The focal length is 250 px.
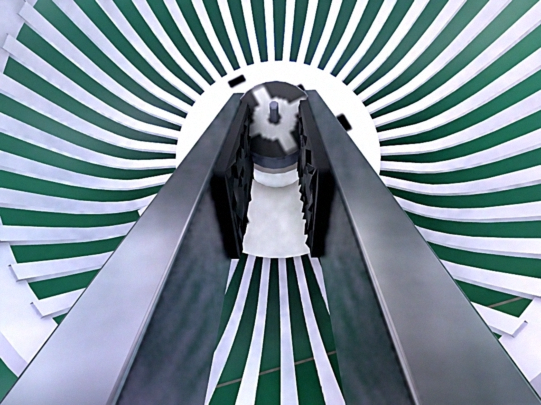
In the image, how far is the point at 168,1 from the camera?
3.97 inches

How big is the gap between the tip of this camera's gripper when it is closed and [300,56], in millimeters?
50

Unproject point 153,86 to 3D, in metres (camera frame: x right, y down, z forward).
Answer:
(-0.054, -0.053, 0.114)

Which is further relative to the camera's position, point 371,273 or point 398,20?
point 398,20

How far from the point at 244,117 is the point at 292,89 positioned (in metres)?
0.019

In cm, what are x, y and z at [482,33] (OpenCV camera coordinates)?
(11.8, -9.5, 13.9)

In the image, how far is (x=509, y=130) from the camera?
13.1 cm

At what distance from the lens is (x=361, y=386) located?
0.027m

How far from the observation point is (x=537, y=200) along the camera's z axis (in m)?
0.126

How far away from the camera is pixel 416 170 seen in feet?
0.345

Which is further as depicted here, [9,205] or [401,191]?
[401,191]

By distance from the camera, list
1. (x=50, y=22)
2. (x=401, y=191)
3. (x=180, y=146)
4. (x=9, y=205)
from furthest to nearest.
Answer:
(x=50, y=22)
(x=401, y=191)
(x=180, y=146)
(x=9, y=205)

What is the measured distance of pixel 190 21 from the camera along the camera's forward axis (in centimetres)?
14.6

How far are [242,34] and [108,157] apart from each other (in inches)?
4.03

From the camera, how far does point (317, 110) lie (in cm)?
6.4

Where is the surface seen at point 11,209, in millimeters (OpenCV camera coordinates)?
(-139, 4, 134)

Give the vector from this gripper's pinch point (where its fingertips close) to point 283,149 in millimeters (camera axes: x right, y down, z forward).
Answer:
(2, 11, -16)

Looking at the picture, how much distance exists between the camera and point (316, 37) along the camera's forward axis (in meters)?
0.142

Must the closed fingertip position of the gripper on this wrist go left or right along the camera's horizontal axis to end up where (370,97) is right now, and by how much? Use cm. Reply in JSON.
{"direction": "right", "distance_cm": 5.3}

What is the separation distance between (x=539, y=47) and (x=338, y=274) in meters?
0.196

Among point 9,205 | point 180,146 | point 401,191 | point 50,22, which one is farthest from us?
point 50,22

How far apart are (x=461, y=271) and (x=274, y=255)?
6.2cm

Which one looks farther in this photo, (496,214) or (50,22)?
(50,22)

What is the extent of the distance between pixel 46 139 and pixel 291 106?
80mm

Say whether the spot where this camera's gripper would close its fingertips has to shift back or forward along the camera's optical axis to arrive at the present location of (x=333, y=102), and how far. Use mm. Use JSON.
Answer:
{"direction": "forward", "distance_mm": 19}

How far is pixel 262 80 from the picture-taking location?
0.111 meters

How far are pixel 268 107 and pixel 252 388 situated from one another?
3.08 inches
